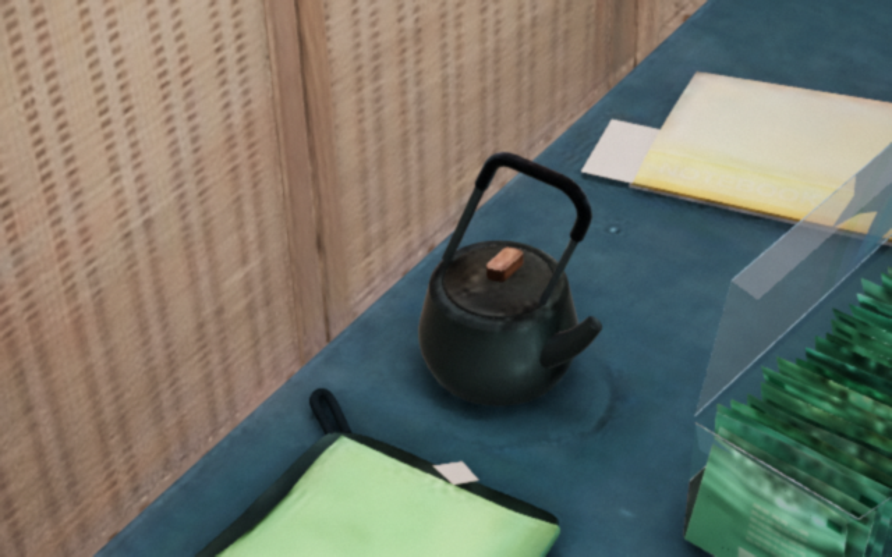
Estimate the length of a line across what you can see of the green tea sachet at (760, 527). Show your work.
Physical span: about 5.3 cm
Edges: (707, 497), (794, 547)
Apparent span = sqrt((794 - 707)^2 + (547 - 497)^2) = 100 px
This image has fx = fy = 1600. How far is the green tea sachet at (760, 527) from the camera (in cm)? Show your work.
Distance = focal length * physical span / apparent span = 1600 * 5.3 / 100 = 84.8 cm
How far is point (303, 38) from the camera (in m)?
1.36
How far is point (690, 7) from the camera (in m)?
1.78
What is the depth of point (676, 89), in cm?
118.2
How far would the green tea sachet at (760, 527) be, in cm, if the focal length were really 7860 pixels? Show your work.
Distance = focal length * physical span / apparent span = 7860 * 5.3 / 100 = 416.6 cm
